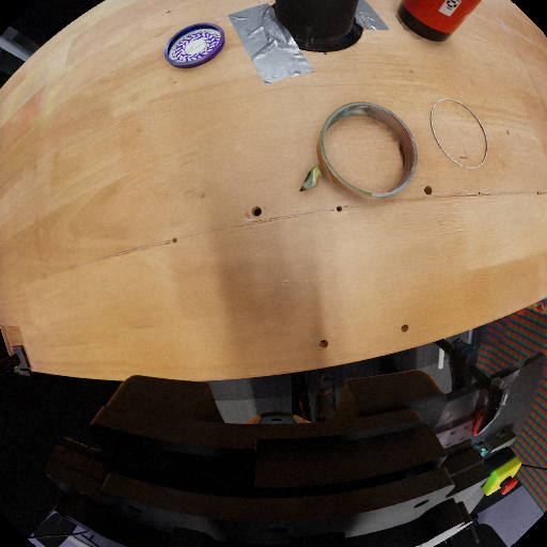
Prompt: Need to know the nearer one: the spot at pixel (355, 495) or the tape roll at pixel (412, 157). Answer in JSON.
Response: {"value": "spot at pixel (355, 495)"}

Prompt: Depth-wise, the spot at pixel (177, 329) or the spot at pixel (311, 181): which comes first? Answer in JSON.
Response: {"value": "spot at pixel (311, 181)"}

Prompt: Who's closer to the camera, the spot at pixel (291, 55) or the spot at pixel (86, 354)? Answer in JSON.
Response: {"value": "spot at pixel (291, 55)"}

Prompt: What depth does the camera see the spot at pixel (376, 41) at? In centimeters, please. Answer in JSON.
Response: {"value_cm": 16.6}

